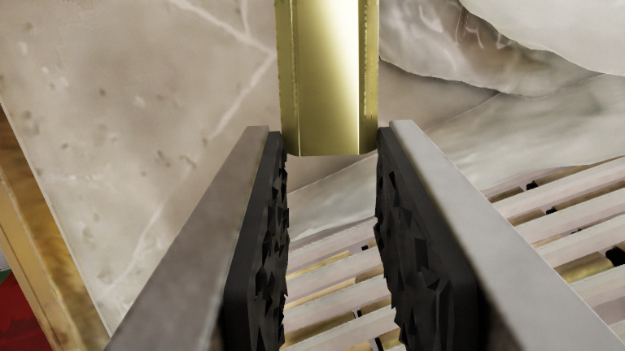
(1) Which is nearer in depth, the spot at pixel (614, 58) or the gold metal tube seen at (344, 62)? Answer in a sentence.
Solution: Pretty sure it's the gold metal tube seen at (344, 62).
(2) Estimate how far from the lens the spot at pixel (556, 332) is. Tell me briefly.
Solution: 3.6 centimetres.
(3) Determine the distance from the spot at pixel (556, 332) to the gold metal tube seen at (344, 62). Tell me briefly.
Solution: roughly 5.6 centimetres
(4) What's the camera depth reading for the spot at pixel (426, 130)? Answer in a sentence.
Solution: It's roughly 26.9 centimetres from the lens.
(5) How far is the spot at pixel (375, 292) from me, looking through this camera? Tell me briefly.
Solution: About 20.3 centimetres.
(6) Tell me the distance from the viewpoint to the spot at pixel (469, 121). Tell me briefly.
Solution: Somewhere near 26.1 centimetres.
